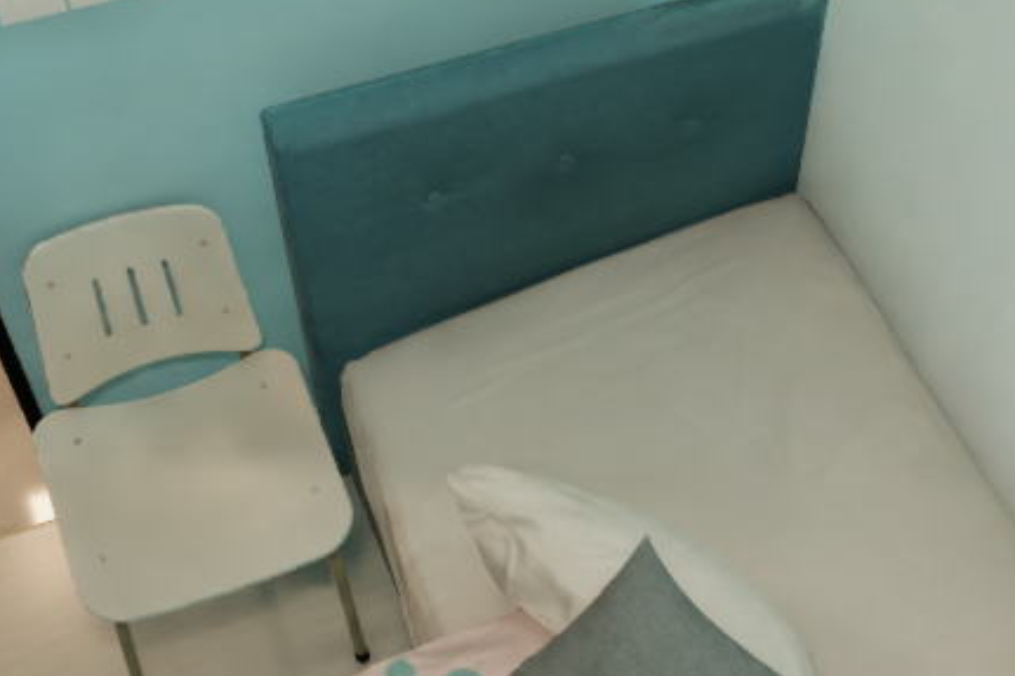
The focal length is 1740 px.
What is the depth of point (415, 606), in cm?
274.4
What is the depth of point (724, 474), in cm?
284.2
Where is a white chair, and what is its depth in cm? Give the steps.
Pixel: (180, 514)
Opposite edges: (49, 494), (317, 416)
Span in pixels = √((317 − 49)² + (494 − 416)²) = 279 px
True span ≈ 42.8 cm
Depth = focal length × true span ÷ span in pixels = 1740 × 42.8 ÷ 279 = 266.9 cm
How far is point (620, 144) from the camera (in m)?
2.877
